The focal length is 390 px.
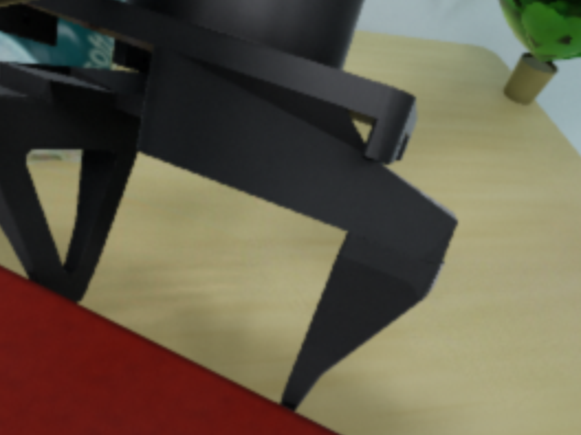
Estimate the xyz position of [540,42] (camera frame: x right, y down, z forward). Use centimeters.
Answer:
(21.1, -14.3, 33.8)

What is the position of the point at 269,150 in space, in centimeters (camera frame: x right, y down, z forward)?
(-0.4, -1.3, 8.2)

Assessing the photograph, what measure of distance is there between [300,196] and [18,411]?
0.302ft

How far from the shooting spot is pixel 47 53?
21.6 cm

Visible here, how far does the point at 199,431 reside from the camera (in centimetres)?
10.0

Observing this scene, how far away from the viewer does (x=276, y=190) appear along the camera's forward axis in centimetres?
8.1

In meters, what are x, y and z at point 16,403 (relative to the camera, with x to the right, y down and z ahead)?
(-0.071, 0.049, 0.100)

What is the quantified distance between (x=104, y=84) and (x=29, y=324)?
8.3 cm

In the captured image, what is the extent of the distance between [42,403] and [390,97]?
112 millimetres

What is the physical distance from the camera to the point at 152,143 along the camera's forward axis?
87 millimetres

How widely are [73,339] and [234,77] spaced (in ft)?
0.289

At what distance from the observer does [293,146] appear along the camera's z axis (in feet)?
0.266

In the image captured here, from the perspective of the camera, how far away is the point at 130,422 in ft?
0.328

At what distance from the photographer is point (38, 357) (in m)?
0.109

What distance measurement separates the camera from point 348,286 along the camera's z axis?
0.265 feet

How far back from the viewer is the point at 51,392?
10.3 centimetres
